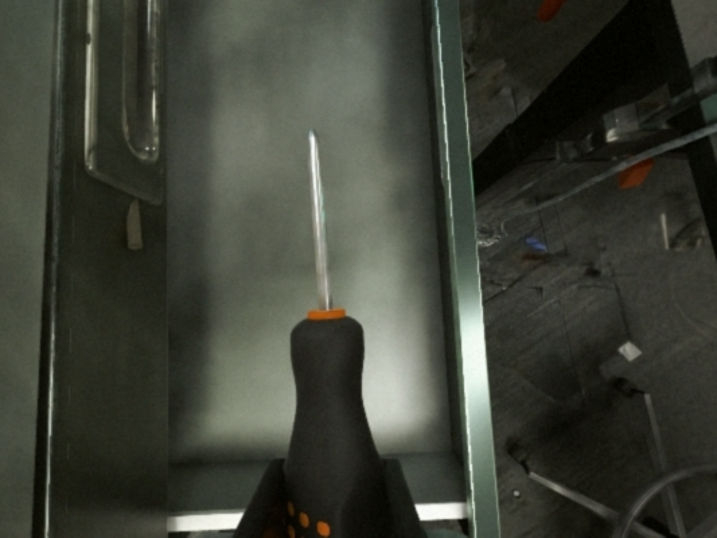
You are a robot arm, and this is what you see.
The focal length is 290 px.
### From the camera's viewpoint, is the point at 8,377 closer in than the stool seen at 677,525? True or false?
True

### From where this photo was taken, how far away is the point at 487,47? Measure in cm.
About 101.6 cm

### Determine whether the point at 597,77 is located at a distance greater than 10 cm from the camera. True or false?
True

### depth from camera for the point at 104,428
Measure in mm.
About 129 mm

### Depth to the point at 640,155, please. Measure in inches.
About 8.8 in

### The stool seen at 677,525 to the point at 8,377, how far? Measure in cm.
About 127.3 cm

